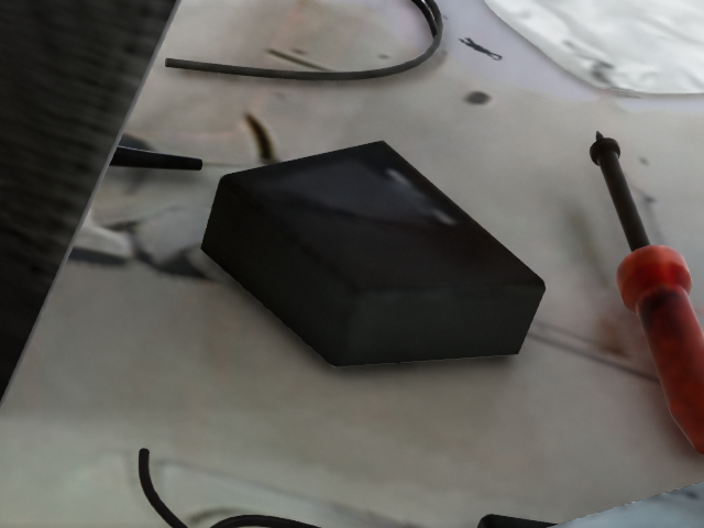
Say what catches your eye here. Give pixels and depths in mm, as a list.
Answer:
- black cord [142,475]: 546 mm
- black box [435,298]: 614 mm

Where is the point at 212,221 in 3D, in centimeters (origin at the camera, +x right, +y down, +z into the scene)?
(-4.9, -1.5, 64.1)

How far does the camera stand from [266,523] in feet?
1.79

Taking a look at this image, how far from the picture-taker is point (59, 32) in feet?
1.61

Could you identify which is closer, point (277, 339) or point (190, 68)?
point (277, 339)

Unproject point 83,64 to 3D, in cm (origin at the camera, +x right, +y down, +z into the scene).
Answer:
(-7.3, -5.4, 49.2)

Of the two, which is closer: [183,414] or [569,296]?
[183,414]

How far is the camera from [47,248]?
522 millimetres

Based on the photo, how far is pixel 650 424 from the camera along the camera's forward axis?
64.5 cm

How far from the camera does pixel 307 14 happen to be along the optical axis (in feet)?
2.71

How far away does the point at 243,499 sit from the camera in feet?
1.82

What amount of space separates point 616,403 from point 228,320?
0.469ft

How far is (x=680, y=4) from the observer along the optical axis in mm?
929

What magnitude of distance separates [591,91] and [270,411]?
0.31m

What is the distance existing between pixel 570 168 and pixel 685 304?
0.12 m

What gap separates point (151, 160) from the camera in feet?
2.22

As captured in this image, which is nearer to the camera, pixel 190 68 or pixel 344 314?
pixel 344 314

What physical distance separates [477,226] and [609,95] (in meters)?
0.22
